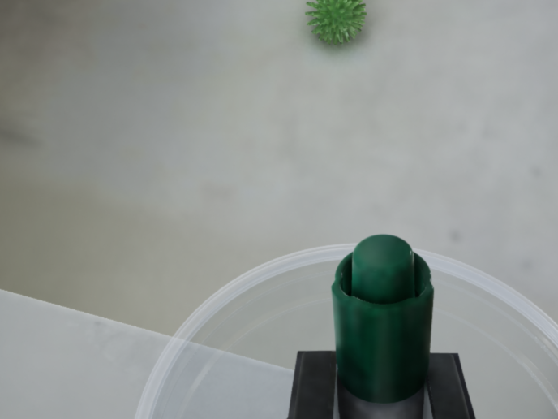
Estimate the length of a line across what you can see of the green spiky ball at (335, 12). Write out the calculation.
Real size ≈ 4.0 cm
Endpoints: (305, 12), (366, 12)
Size in pixels = 366 − 305 = 61 px
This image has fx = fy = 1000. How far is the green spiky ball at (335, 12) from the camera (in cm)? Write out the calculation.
Depth = focal length × real size ÷ size in pixels = 1000 × 4.0 ÷ 61 = 65.6 cm
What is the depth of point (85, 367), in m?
0.305
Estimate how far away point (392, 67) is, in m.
0.654
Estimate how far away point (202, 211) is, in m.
0.586
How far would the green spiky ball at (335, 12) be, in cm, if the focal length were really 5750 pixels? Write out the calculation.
Depth = focal length × real size ÷ size in pixels = 5750 × 4.0 ÷ 61 = 377.0 cm
